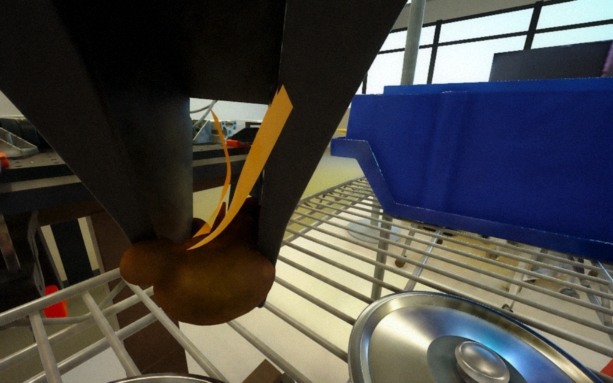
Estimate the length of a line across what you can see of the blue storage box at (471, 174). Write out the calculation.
True size ≈ 13.7 cm
Opposite edges: (471, 82), (471, 232)
Apparent size = 232 − 82 = 150 px
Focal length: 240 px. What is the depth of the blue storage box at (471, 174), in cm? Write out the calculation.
Depth = focal length × true size ÷ apparent size = 240 × 13.7 ÷ 150 = 21.9 cm
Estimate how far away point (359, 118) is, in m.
0.27
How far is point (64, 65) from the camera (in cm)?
3.6
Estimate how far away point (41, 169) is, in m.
0.23
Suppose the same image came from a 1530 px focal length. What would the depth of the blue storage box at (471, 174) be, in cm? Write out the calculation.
Depth = focal length × true size ÷ apparent size = 1530 × 13.7 ÷ 150 = 139.7 cm
